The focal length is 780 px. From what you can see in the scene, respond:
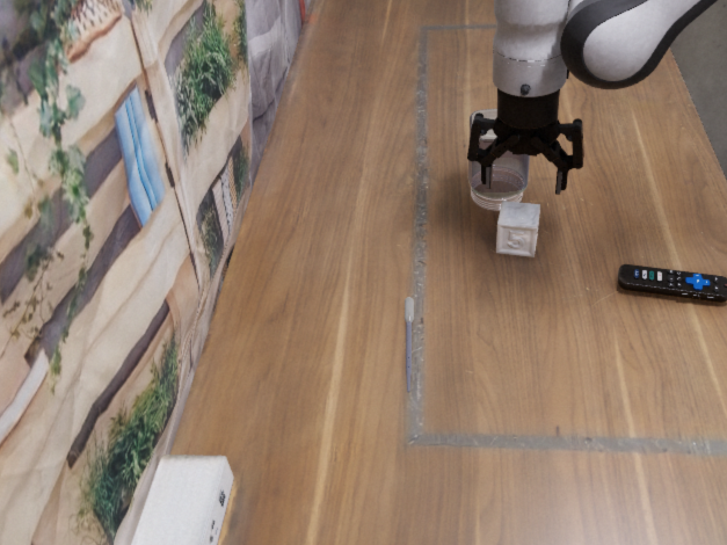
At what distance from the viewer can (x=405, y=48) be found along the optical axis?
157.5 centimetres

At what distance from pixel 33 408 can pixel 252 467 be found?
13.19 inches

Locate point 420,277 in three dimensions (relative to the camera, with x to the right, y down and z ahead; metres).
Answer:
(0.079, 0.007, 1.073)

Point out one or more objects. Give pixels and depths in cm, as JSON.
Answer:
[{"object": "white cube", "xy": [523, 234], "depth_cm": 106.5}, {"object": "black tv remote", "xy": [719, 288], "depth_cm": 98.7}, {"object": "white box", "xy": [188, 493], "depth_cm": 79.9}]

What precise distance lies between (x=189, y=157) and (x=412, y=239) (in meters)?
0.363

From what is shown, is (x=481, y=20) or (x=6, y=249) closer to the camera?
(x=6, y=249)

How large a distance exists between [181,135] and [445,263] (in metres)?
0.408

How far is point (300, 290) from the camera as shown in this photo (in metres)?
1.073

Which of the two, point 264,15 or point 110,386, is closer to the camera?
point 110,386

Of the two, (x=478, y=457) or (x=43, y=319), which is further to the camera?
(x=478, y=457)

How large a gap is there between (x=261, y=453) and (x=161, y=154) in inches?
13.63

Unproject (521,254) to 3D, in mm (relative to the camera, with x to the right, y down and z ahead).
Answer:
(222, -25, 1088)

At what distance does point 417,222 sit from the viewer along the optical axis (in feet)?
3.815

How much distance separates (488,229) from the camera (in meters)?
1.139

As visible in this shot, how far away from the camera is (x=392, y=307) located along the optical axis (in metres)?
1.035

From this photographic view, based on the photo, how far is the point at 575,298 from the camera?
1.021 metres

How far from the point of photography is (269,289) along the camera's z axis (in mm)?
1080

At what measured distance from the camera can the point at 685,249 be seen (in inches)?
42.25
